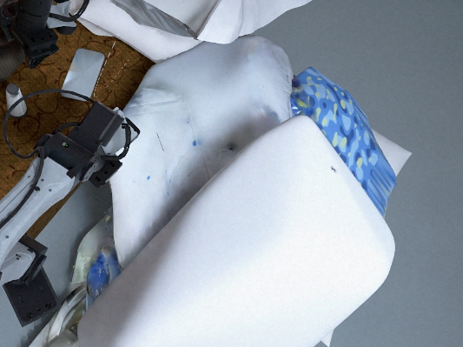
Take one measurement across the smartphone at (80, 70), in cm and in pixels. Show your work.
Actual size ≈ 7.5 cm
Opposite edges: (69, 66), (97, 77)
Size in pixels = sqrt((97 - 69)^2 + (77 - 66)^2) = 30 px
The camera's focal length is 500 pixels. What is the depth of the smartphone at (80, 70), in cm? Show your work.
Depth = focal length * actual size / size in pixels = 500 * 7.5 / 30 = 125.0 cm
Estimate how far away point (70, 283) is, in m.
1.371
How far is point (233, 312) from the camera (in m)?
0.899
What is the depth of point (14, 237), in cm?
65.5
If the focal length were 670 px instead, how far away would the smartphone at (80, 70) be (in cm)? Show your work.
Depth = focal length * actual size / size in pixels = 670 * 7.5 / 30 = 167.5 cm
